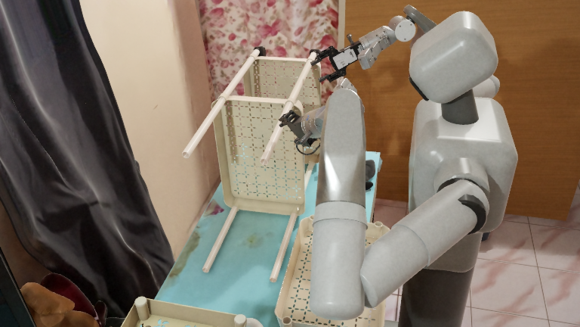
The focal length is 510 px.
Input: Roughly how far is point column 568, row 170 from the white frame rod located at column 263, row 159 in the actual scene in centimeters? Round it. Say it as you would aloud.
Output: One hundred eighty-nine centimetres
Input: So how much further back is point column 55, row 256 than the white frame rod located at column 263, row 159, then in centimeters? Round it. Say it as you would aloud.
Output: Twenty-six centimetres
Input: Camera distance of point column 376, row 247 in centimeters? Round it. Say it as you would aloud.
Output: Eighty-five centimetres
